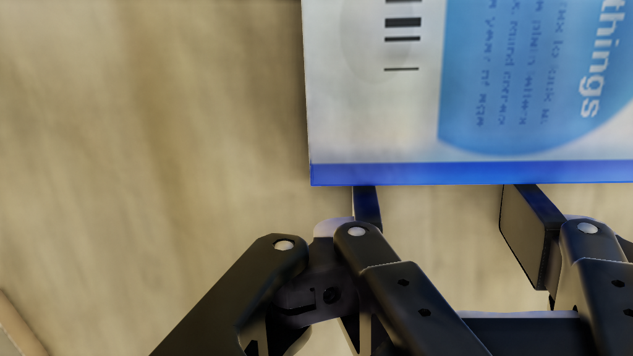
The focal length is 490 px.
Q1. the camera and the spot at <201, 168> more than 29 centimeters apart?
A1. no

Q2. the camera and the spot at <111, 106> more than 40 centimeters apart?
A2. no

Q3. the camera and the spot at <458, 219> more than 30 centimeters apart?
A3. no

Q4. the camera and the spot at <275, 201> more than 10 centimeters apart?
A4. yes

Q5. the camera and the spot at <306, 206> more than 40 centimeters apart?
A5. no

